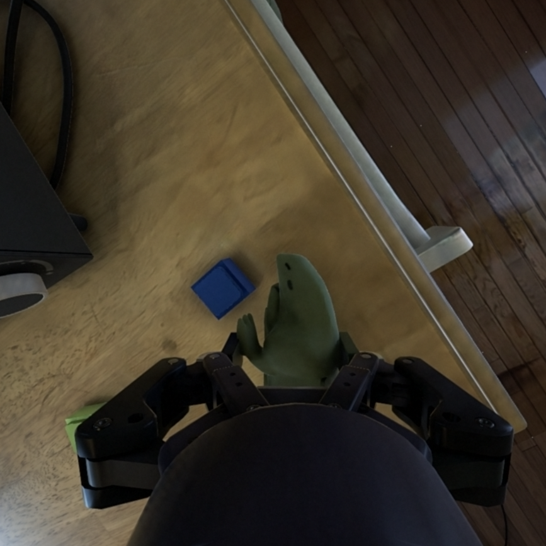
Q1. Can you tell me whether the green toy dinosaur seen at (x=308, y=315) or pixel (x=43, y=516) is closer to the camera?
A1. the green toy dinosaur seen at (x=308, y=315)

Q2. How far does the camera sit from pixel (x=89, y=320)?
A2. roughly 273mm

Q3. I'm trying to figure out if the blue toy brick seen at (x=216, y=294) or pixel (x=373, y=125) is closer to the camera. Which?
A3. the blue toy brick seen at (x=216, y=294)

